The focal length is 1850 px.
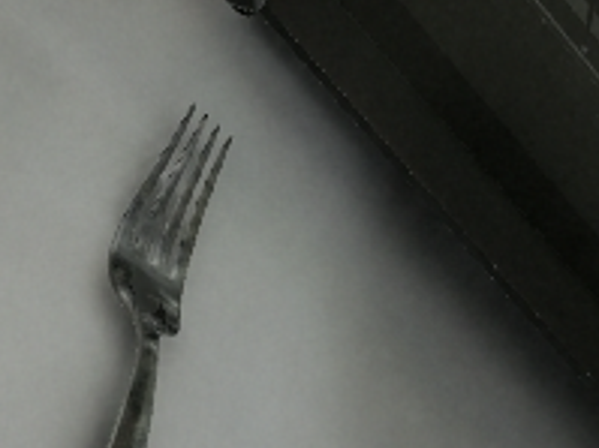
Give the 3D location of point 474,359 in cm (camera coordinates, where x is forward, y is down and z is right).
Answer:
(60.7, 4.4, 5.7)

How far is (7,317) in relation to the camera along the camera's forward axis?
0.440 m

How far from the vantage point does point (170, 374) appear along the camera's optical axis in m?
0.478

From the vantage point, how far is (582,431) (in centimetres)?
64.1

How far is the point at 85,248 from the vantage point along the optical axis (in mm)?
476

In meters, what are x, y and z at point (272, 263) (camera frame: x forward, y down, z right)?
(0.541, 0.011, -0.008)

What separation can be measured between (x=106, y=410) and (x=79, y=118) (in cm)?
9.0

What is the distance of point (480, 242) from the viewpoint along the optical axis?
1.943 feet

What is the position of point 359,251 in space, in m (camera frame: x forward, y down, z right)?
(0.584, 0.008, 0.019)

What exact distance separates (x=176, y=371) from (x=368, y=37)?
13.6cm

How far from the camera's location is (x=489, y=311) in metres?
0.631

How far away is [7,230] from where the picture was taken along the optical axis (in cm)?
45.5

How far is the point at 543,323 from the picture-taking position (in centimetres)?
61.5

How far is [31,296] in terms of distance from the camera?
17.73 inches
